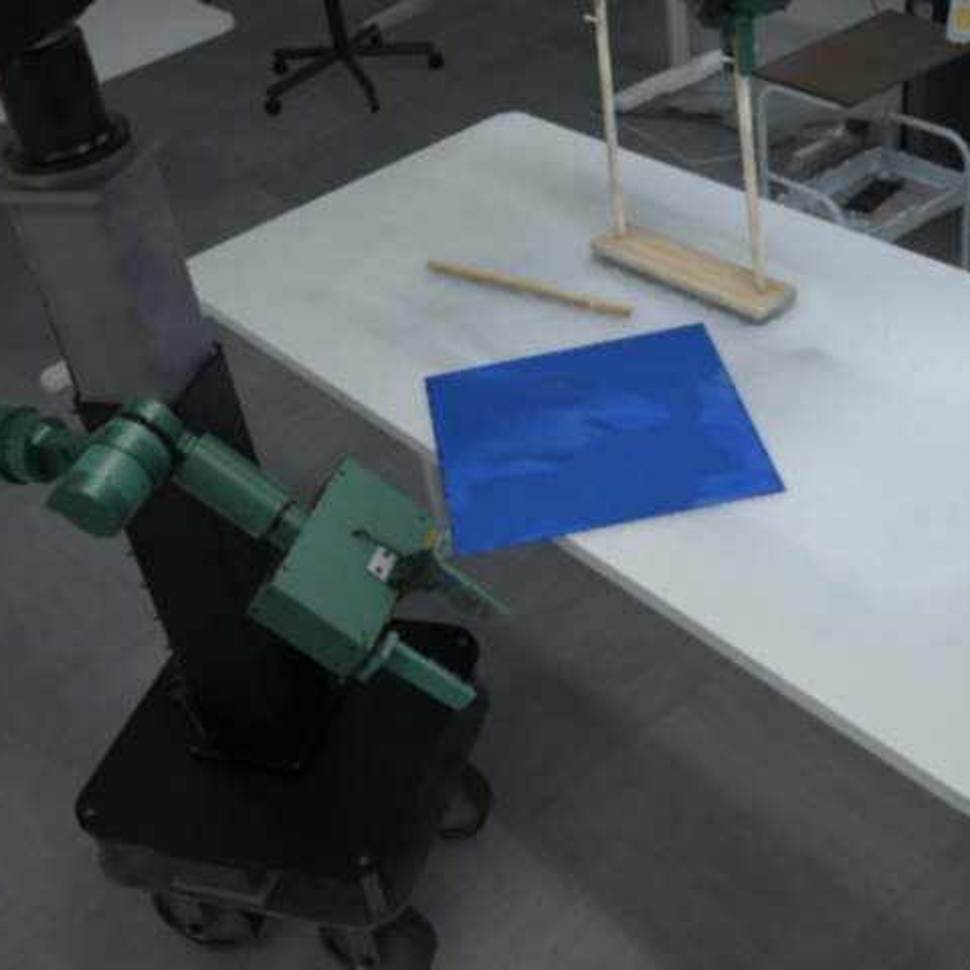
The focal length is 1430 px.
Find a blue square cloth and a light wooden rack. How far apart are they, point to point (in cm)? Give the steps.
Blue square cloth: at (540, 481), depth ~ 176.8 cm
Light wooden rack: at (748, 300), depth ~ 198.2 cm
Offset in the image plane ~ 39.0 cm
Depth offset = 198.2 - 176.8 = 21.4 cm
Distance = sqrt(offset in the image plane**2 + depth offset**2) = sqrt(39.0**2 + 21.4**2) = 44.5 cm
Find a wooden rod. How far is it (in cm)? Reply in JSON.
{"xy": [504, 279], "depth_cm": 215.7}
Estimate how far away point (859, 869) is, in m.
2.135
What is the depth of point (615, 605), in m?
2.670
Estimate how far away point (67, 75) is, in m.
1.416
